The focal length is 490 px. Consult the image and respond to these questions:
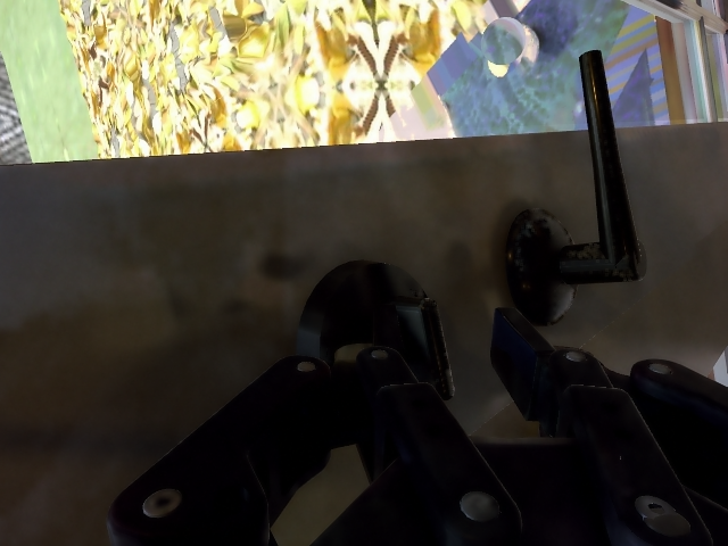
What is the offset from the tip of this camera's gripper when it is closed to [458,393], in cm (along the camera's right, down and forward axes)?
(1.6, 3.5, 5.4)

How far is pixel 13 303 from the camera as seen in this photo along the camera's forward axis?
114 millimetres

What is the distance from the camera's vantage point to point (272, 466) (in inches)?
3.97

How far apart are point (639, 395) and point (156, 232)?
0.437 ft

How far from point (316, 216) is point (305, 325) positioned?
0.040 meters

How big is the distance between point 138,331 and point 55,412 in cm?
2.7

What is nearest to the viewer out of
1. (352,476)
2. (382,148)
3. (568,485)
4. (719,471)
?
(568,485)

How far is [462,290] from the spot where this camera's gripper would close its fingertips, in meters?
0.066

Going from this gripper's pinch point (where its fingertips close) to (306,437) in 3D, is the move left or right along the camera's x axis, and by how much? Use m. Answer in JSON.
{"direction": "left", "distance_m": 0.041}

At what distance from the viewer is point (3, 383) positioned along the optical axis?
0.368 feet

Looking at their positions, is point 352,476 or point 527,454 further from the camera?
point 352,476

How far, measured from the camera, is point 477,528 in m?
0.066

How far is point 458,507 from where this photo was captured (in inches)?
2.74

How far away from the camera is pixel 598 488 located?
79 mm

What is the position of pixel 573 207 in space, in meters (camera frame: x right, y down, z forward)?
(0.138, -0.043, 0.323)

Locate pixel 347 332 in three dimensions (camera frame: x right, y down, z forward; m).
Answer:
(-0.006, 0.020, 0.166)

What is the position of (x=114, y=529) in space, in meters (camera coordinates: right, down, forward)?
(-0.037, 0.038, 0.072)

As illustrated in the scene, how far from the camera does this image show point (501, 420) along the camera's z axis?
249 millimetres

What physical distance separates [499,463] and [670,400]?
52 mm

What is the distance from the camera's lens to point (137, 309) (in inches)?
5.23

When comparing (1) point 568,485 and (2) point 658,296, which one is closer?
(1) point 568,485

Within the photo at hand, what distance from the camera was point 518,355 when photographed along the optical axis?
0.145 meters

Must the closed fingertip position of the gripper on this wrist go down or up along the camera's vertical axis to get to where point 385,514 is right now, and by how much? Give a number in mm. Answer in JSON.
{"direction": "down", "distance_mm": 18}

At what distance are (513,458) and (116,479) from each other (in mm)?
100

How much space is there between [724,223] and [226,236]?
0.675 m

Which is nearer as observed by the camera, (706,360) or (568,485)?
(568,485)

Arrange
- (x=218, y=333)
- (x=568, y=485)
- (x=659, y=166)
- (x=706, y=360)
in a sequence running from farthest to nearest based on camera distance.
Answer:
(x=706, y=360) → (x=659, y=166) → (x=218, y=333) → (x=568, y=485)
